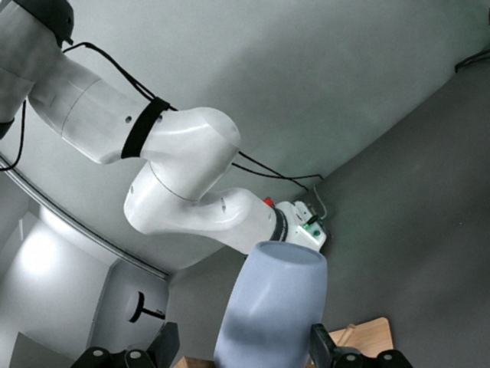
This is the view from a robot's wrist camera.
Please report the distance between the fingertips and point (212, 208). Answer: 0.257 metres
Please report the distance between the fingertips and point (426, 314). Answer: 0.339 metres
Please report the distance between the fingertips and point (344, 276). Answer: 0.352 metres
